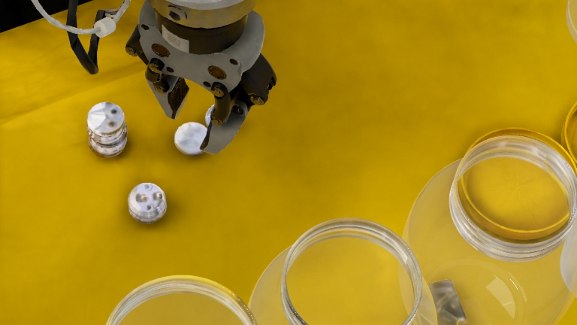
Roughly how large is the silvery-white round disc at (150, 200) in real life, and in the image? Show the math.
Physical size ≈ 2.6 cm
Edge pixels: (127, 200), (166, 200)
Apparent size = 166 - 127 = 39 px
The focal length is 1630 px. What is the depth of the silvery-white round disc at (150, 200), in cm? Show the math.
Depth = focal length × physical size / apparent size = 1630 × 2.6 / 39 = 108.7 cm
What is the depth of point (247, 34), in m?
1.002
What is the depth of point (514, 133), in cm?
117.0
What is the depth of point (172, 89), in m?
1.076
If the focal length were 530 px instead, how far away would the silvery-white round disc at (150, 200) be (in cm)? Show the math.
Depth = focal length × physical size / apparent size = 530 × 2.6 / 39 = 35.3 cm
